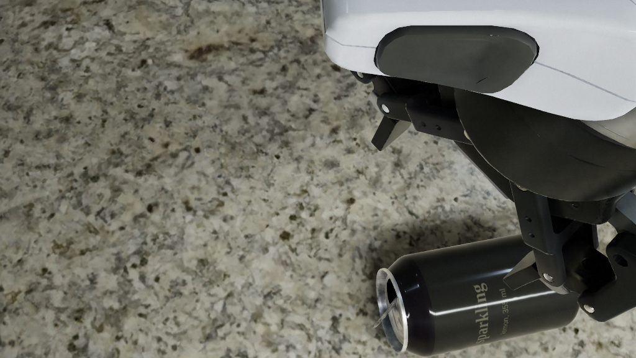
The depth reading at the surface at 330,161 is 487 millimetres.
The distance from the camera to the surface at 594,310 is 257 millimetres.
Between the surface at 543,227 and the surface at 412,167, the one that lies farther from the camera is the surface at 412,167.
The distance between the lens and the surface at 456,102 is 205 millimetres.
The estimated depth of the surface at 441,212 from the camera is 482 millimetres.
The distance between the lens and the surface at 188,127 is 484 millimetres.
